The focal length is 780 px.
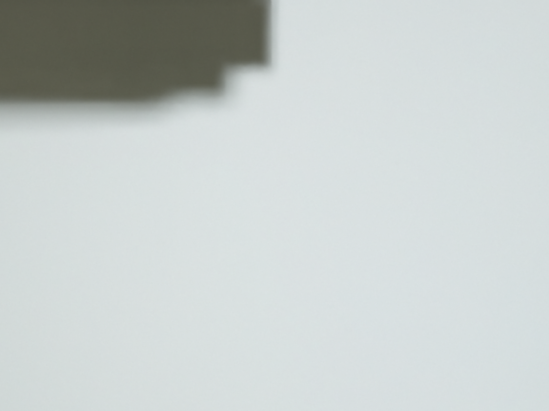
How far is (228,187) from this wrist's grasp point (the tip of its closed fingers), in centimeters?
12.5

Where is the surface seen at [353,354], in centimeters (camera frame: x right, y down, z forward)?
(2.4, 4.5, 23.6)

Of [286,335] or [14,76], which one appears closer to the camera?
[14,76]

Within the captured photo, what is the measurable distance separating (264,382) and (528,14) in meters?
0.131

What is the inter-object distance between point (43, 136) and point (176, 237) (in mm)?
46

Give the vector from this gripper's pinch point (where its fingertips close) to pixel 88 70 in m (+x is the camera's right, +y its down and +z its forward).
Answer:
(-0.046, -0.038, 0.112)

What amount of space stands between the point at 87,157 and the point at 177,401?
82 mm

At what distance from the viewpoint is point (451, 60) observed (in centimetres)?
20.2

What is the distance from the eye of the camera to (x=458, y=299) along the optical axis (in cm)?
22.9

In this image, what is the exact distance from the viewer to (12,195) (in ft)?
0.707

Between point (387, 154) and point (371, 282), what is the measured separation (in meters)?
0.039

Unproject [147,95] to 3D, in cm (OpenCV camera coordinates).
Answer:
(-3.4, -2.9, 20.5)

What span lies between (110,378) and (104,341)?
13mm

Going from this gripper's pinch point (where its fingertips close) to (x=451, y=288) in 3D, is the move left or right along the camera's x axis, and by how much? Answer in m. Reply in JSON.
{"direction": "right", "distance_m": 0.055}

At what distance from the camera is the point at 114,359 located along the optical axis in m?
0.235

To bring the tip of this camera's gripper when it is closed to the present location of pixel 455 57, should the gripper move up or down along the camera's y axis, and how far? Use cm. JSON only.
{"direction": "up", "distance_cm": 4.1}

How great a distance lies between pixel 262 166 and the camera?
213 mm

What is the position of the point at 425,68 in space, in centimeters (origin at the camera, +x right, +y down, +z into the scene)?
(4.0, -3.6, 20.3)

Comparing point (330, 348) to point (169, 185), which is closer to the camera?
point (169, 185)

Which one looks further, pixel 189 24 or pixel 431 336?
pixel 431 336

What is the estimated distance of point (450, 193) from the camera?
21.6 centimetres

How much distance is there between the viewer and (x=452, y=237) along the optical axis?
0.726 feet

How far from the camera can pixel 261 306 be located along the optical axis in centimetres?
22.9

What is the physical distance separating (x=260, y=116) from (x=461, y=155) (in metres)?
0.056

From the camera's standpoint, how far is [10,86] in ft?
0.669
